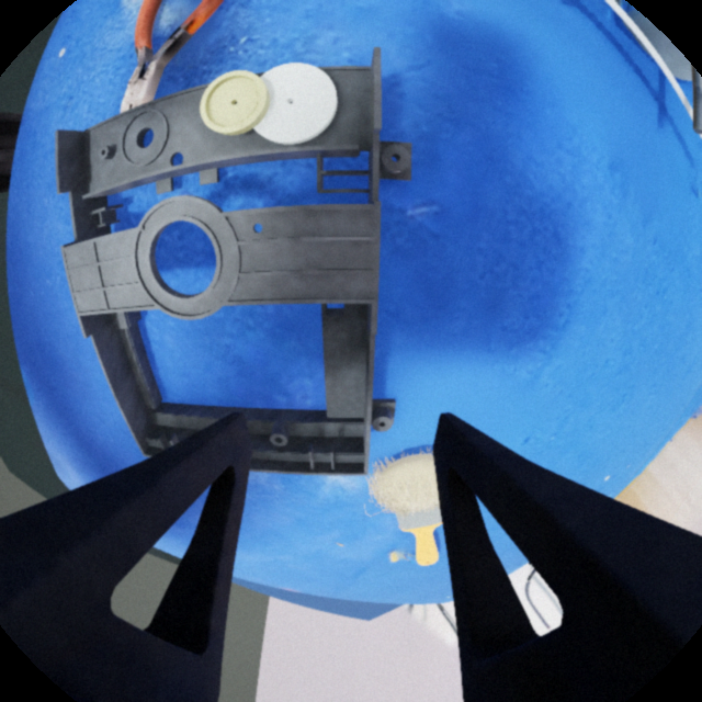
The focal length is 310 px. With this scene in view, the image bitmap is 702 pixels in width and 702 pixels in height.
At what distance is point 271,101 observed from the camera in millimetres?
74

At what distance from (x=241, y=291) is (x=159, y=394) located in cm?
10.5

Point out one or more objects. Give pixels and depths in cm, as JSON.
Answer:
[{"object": "orange handled brush", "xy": [419, 486], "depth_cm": 15.8}]

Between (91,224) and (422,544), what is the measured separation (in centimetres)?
29.6

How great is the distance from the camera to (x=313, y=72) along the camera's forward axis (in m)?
0.069

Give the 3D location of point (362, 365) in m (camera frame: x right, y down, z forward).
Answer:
(0.005, 0.006, 0.131)

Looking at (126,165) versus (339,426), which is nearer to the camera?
(126,165)

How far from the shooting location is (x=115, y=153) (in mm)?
80

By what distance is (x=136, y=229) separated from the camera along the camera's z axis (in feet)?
0.260

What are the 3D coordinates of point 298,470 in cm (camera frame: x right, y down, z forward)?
(-2.5, 5.7, 13.9)

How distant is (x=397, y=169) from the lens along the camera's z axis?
3.65 inches

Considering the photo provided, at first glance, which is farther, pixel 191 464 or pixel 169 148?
pixel 169 148

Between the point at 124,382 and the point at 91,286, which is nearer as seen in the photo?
the point at 91,286

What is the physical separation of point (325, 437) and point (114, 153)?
0.165m

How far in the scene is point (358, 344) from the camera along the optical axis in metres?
0.126

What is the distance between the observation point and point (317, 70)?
0.069 metres

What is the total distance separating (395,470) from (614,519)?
145mm

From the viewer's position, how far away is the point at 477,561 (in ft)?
0.177
